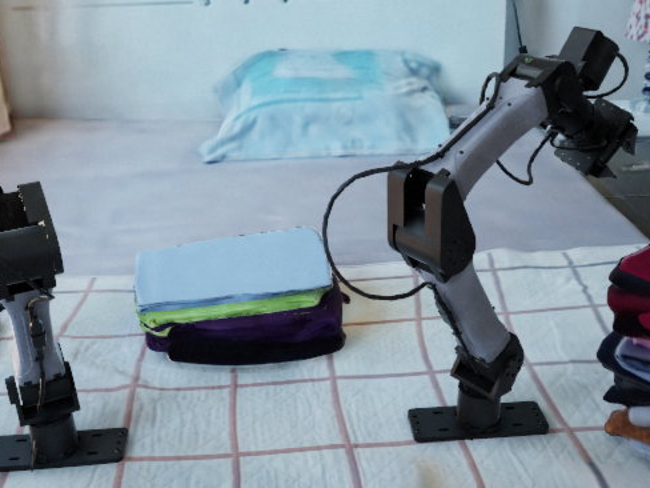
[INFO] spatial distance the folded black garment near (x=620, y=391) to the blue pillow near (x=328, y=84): 1.51 m
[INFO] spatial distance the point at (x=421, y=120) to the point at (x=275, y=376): 1.26 m
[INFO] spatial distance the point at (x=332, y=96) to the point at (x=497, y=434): 1.41 m
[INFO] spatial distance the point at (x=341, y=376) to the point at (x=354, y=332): 0.15 m
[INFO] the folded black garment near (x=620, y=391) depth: 1.12 m
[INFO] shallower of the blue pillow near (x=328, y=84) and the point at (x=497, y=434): the point at (x=497, y=434)
